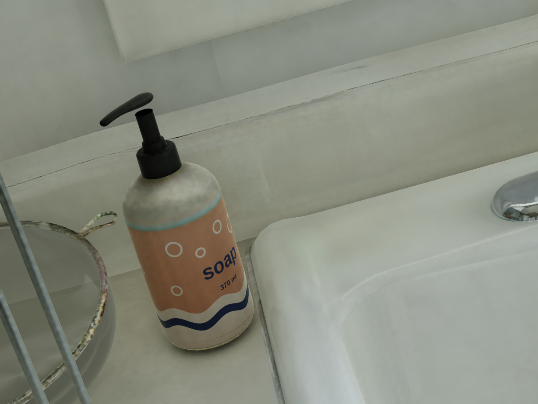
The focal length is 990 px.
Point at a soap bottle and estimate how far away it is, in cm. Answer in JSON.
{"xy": [183, 227], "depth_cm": 63.2}
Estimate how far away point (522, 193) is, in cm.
73.2
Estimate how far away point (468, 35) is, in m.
0.82
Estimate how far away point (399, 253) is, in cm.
72.0
